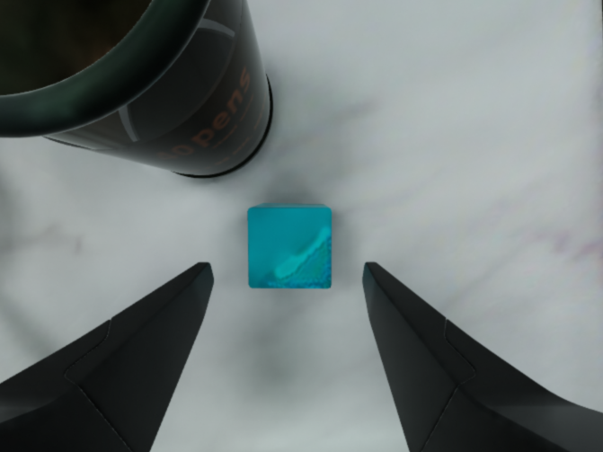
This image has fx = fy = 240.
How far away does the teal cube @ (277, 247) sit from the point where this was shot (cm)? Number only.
10.7

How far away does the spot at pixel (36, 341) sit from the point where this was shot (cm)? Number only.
15.4

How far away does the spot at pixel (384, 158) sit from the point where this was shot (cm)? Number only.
14.2

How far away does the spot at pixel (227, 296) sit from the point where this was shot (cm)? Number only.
15.0

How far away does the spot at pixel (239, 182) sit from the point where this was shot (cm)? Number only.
14.5

